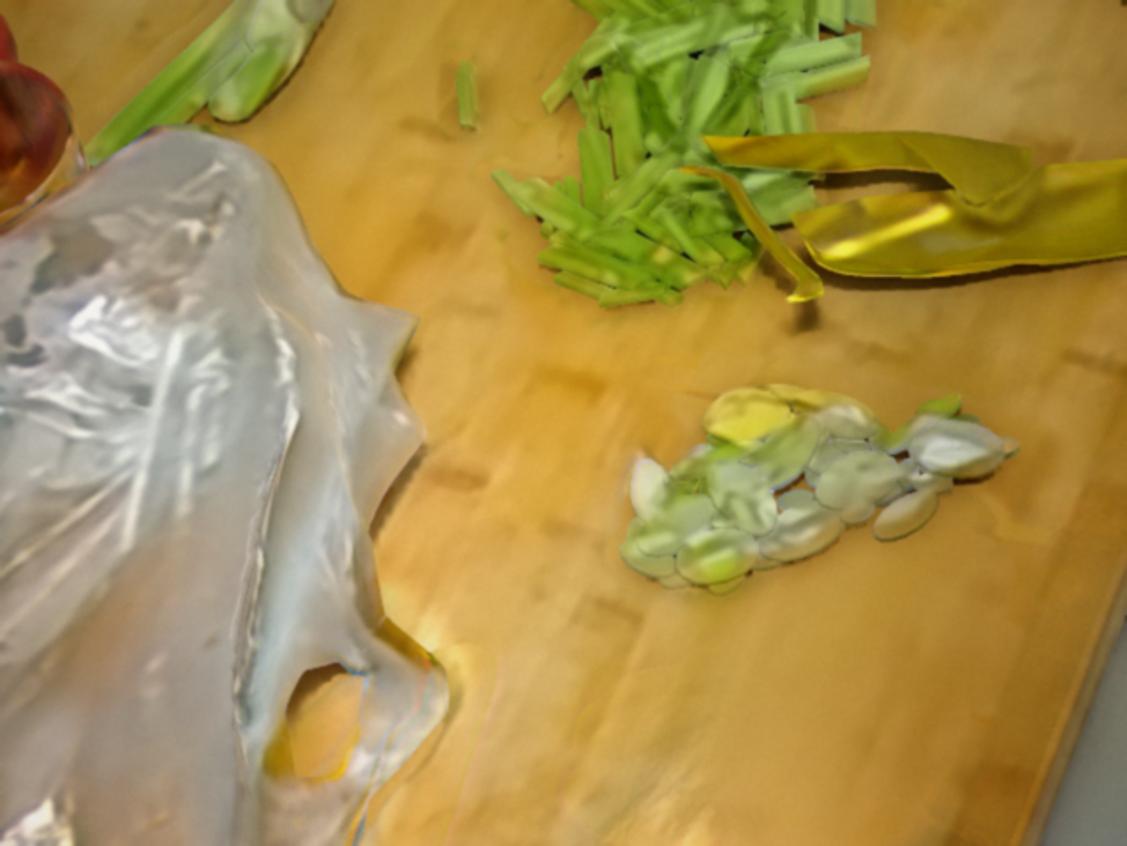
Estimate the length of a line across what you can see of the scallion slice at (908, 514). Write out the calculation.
Real size ~ 2.3 cm
Edge pixels: (873, 535), (938, 497)
Apparent size = sqrt((938 - 873)**2 + (535 - 497)**2) = 75 px
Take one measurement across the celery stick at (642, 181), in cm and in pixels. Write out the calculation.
Real size ~ 3.9 cm
Edge pixels: (606, 216), (691, 136)
Apparent size = sqrt((691 - 606)**2 + (216 - 136)**2) = 117 px
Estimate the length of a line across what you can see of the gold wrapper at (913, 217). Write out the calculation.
Real size ~ 4.8 cm
Edge pixels: (913, 130), (913, 276)
Apparent size = 276 - 130 = 146 px
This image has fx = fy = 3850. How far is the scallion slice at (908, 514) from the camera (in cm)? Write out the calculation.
Depth = focal length * real size / apparent size = 3850 * 2.3 / 75 = 118.1 cm
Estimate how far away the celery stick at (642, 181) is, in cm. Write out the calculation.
Depth = focal length * real size / apparent size = 3850 * 3.9 / 117 = 128.3 cm
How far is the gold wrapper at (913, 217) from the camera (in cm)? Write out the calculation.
Depth = focal length * real size / apparent size = 3850 * 4.8 / 146 = 126.6 cm
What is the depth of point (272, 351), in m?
1.107
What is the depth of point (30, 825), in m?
1.087
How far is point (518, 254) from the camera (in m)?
1.255
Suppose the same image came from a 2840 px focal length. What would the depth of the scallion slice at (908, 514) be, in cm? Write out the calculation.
Depth = focal length * real size / apparent size = 2840 * 2.3 / 75 = 87.1 cm
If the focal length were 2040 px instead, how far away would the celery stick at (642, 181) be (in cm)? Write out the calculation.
Depth = focal length * real size / apparent size = 2040 * 3.9 / 117 = 68.0 cm
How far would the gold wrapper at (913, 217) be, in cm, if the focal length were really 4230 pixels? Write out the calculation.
Depth = focal length * real size / apparent size = 4230 * 4.8 / 146 = 139.1 cm
